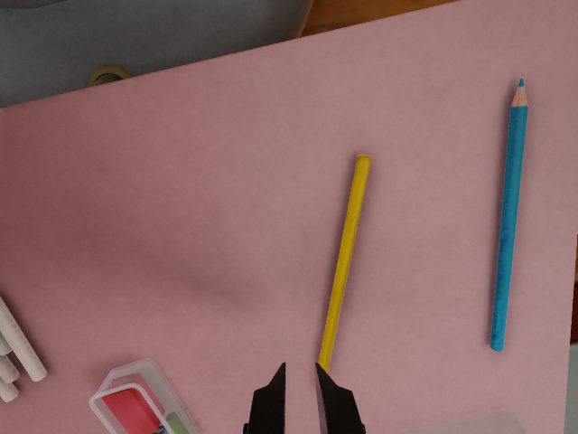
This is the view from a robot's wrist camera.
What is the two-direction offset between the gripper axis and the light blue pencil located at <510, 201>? Right 11.6 centimetres / up 8.4 centimetres.
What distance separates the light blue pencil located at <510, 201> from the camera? About 17.9 centimetres.
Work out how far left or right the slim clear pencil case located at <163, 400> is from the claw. Left 9.0 centimetres.
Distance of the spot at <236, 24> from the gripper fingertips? About 35.9 centimetres.
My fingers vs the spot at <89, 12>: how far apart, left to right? Left 22.3 centimetres.
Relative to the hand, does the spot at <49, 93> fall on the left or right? Left.
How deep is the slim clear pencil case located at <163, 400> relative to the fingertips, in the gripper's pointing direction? About 4.6 centimetres.
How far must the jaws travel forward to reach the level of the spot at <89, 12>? About 21.7 centimetres.
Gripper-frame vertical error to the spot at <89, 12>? Up 27.9 centimetres.
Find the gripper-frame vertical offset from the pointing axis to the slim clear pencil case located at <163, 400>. Down 5.1 centimetres.
